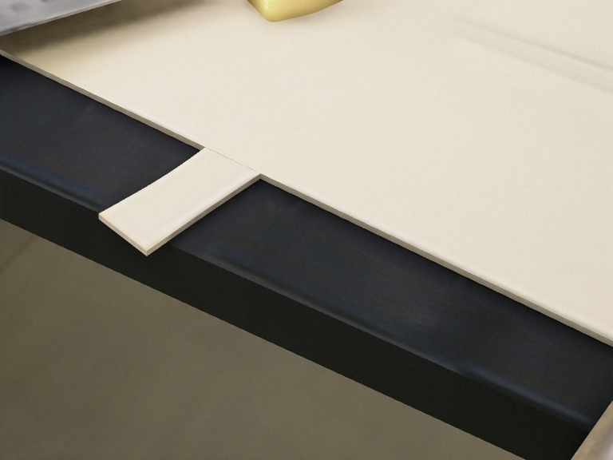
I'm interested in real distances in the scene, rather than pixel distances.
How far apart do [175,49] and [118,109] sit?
0.032 m

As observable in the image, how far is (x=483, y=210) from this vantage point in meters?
0.428

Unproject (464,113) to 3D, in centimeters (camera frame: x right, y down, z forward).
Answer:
(5.0, -3.7, 45.8)

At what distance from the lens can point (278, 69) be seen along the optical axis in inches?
18.40

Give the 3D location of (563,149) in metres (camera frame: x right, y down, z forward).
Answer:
(0.079, -0.025, 0.449)

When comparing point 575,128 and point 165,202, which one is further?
point 575,128

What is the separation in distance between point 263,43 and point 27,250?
109.2cm

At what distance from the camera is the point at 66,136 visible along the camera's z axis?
0.443m

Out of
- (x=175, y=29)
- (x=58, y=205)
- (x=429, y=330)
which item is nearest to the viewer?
(x=429, y=330)

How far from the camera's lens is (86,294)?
149.2 centimetres

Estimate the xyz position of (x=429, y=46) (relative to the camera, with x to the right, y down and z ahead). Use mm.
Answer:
(40, -60, 480)

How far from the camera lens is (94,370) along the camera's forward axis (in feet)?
4.671

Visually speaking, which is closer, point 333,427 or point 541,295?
point 541,295

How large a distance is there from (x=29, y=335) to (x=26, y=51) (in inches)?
39.89

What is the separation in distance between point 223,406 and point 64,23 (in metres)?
0.955

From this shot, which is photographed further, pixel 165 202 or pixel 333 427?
pixel 333 427

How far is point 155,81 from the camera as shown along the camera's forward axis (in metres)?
0.460

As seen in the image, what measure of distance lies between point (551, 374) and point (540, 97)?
0.111 m

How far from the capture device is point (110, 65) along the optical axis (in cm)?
46.4

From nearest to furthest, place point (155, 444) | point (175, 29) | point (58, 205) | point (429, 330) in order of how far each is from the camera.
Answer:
point (429, 330)
point (58, 205)
point (175, 29)
point (155, 444)

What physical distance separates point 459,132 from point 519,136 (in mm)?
19

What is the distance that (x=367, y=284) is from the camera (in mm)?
409

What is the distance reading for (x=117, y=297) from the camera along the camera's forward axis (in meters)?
1.492
